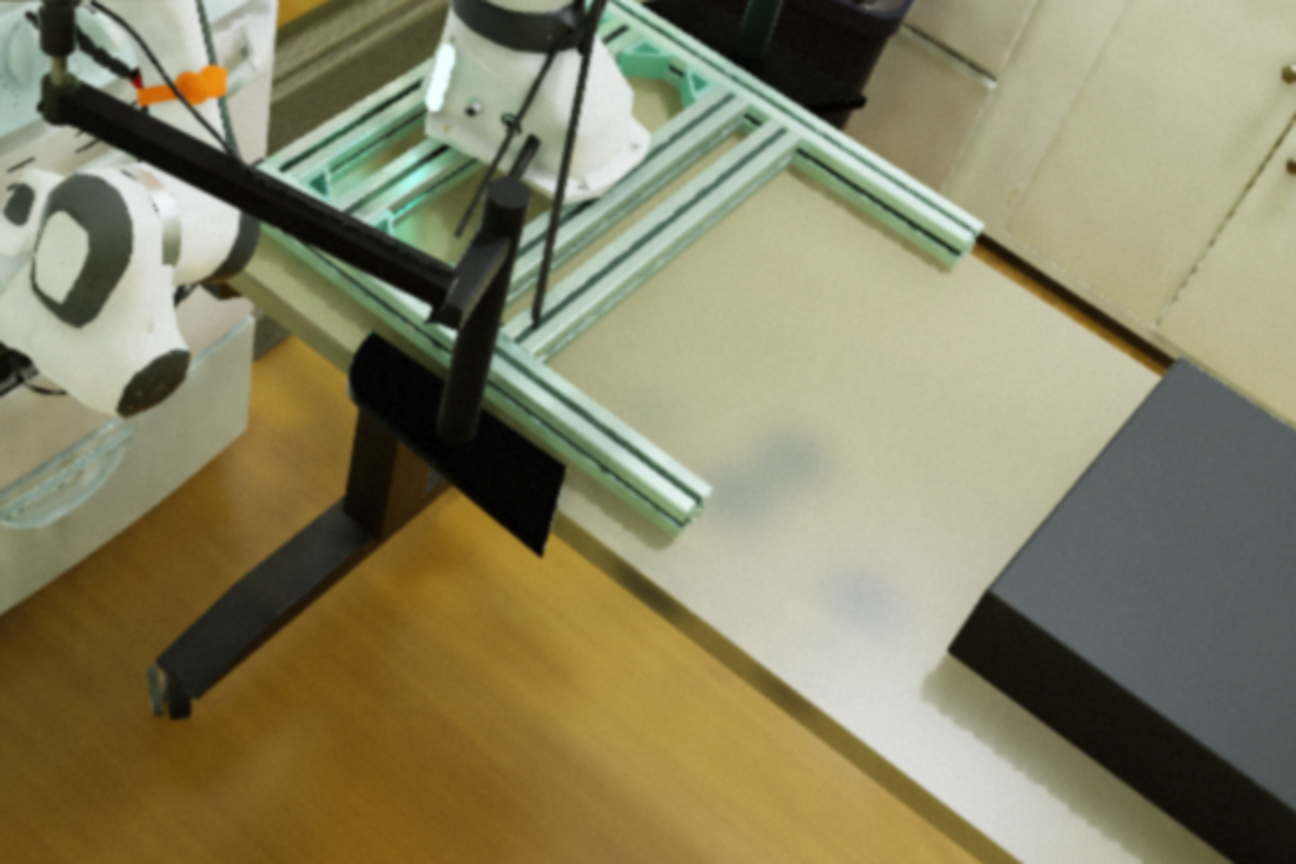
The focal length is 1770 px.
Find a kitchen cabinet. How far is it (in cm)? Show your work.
Pixel: (1278, 24)
Endpoints: (1092, 67), (1263, 163)
Size in pixels = sqrt((1263 - 1092)**2 + (163 - 67)**2) = 196 px
Physical size ~ 28.4 cm
Depth = focal length * physical size / size in pixels = 1770 * 28.4 / 196 = 256.5 cm
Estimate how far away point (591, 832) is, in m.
2.146
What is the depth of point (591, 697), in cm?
226.7
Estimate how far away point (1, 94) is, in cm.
155.9
